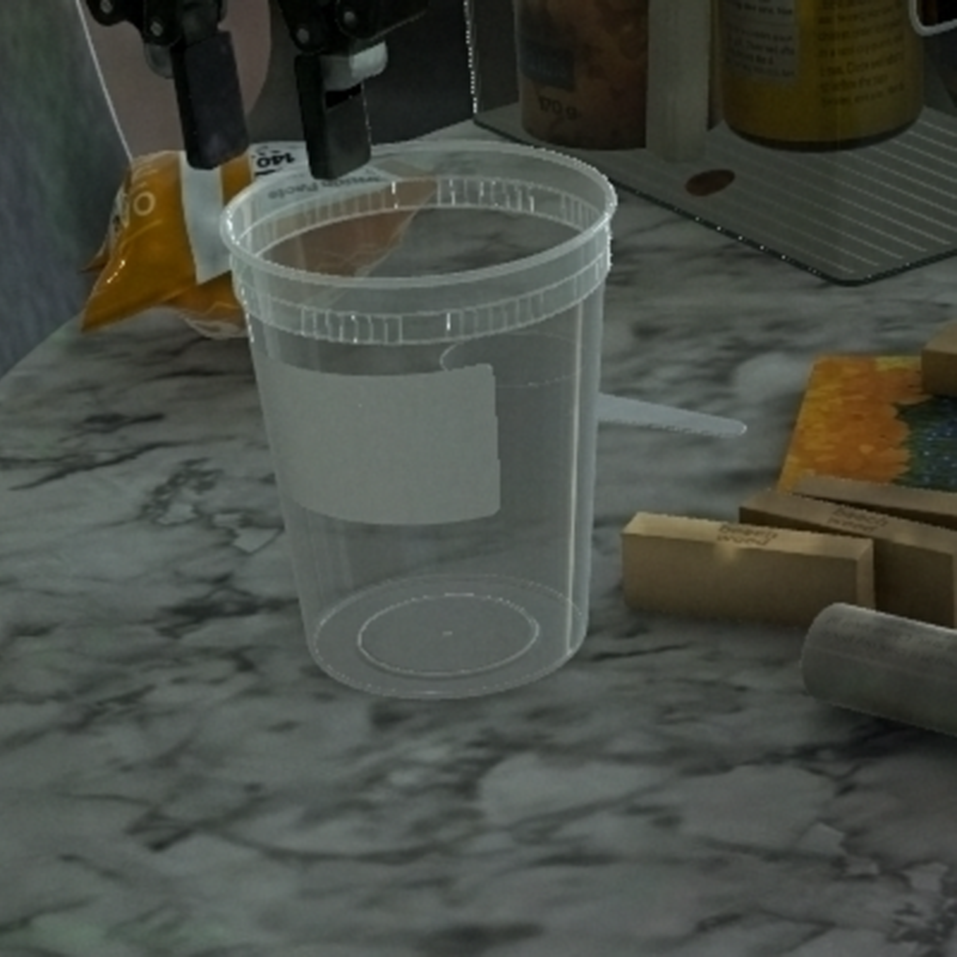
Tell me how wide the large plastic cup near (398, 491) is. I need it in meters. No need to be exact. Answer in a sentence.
The width of the large plastic cup near (398, 491) is 0.1 meters.
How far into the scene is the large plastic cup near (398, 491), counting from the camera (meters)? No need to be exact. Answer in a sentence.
The distance between the lens and the large plastic cup near (398, 491) is 1.2 meters.
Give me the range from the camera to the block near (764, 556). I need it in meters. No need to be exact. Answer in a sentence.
The estimated depth of the block near (764, 556) from the camera is 1.3 meters.
